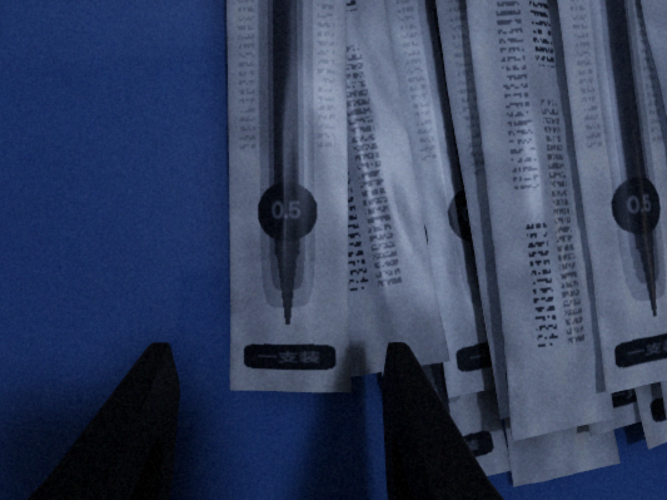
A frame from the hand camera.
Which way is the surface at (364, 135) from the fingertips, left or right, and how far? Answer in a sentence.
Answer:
The lateral offset of the surface at (364, 135) from the gripper fingertips is 1.7 centimetres to the right.
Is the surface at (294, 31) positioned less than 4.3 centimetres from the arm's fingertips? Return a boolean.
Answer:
false
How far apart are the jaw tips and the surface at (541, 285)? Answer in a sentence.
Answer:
The distance from the fingertips to the surface at (541, 285) is 5.6 centimetres.
